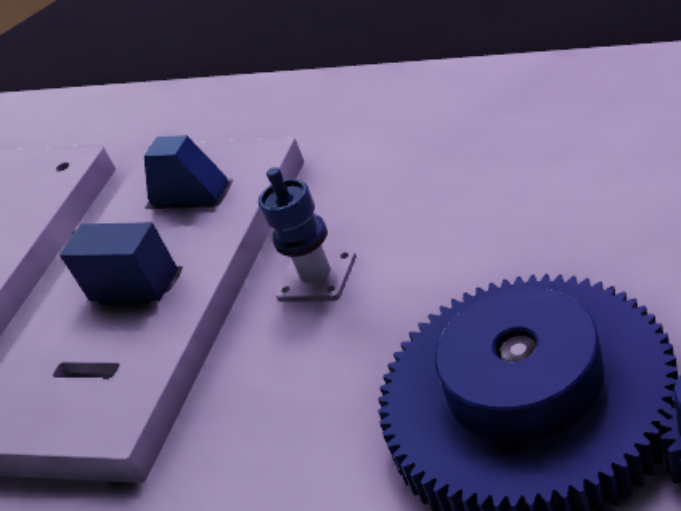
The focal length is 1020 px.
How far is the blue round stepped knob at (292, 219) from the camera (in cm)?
25.0
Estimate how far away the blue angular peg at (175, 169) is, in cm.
27.2
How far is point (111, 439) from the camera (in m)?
0.23
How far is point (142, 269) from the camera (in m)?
0.25
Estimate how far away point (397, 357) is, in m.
0.22
